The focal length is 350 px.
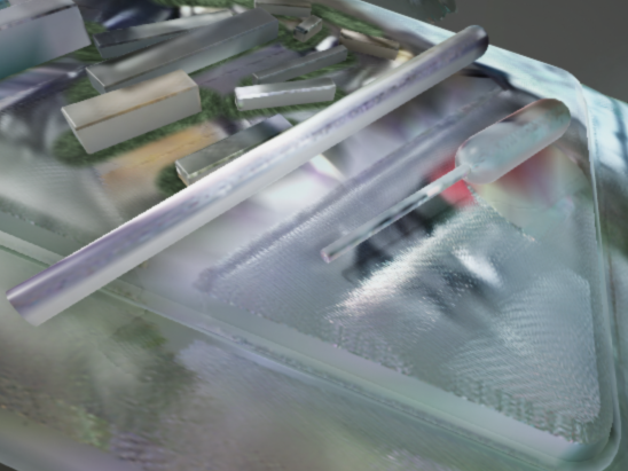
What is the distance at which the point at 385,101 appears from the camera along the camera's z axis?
18.9 cm

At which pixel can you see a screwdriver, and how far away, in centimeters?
[538,128], 18.3 centimeters

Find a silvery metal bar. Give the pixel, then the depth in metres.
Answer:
(313, 88), 0.197 metres

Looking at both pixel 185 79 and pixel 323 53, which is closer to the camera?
pixel 185 79

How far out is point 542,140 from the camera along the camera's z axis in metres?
0.186

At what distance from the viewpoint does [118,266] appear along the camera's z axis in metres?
0.125

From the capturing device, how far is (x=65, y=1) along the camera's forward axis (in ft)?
0.607

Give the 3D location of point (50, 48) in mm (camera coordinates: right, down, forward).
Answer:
(-139, -99, 188)

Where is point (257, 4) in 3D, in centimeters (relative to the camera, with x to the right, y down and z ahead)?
(-3.8, -15.5, 24.1)

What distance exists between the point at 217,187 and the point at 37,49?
136 millimetres

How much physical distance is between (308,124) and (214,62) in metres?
0.086

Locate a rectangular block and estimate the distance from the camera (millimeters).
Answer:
[33,42], 181 millimeters

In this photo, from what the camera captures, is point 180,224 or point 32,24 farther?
point 32,24

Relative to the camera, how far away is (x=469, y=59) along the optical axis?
22.9 cm

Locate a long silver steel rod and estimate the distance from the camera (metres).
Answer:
[83, 282], 0.119 metres

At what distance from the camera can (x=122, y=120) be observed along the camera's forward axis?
161 mm

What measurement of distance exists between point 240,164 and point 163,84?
6.4 cm

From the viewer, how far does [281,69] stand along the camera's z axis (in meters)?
0.205

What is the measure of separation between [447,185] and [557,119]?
0.080m

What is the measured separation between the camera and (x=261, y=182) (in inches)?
6.07

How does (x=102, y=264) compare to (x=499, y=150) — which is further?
(x=499, y=150)
